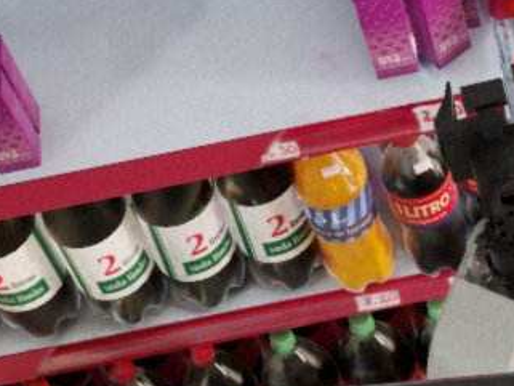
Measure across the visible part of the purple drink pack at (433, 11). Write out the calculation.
True size: about 5.8 cm
Endpoints: (410, 18), (461, 3)
Size in pixels = sqrt((461 - 410)^2 + (18 - 3)^2) = 53 px
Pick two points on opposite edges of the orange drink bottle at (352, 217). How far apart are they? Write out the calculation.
True size: about 7.8 cm
Endpoints: (314, 231), (377, 209)
Size in pixels = sqrt((377 - 314)^2 + (231 - 209)^2) = 67 px
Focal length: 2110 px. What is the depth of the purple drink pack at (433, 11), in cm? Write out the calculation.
Depth = focal length * true size / size in pixels = 2110 * 5.8 / 53 = 230.9 cm
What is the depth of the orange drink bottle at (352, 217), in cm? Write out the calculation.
Depth = focal length * true size / size in pixels = 2110 * 7.8 / 67 = 245.6 cm
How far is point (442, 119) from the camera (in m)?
2.112
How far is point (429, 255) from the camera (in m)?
2.520
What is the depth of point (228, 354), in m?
2.651
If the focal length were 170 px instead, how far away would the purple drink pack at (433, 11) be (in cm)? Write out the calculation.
Depth = focal length * true size / size in pixels = 170 * 5.8 / 53 = 18.6 cm
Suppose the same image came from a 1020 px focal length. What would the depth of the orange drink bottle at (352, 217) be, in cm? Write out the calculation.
Depth = focal length * true size / size in pixels = 1020 * 7.8 / 67 = 118.7 cm
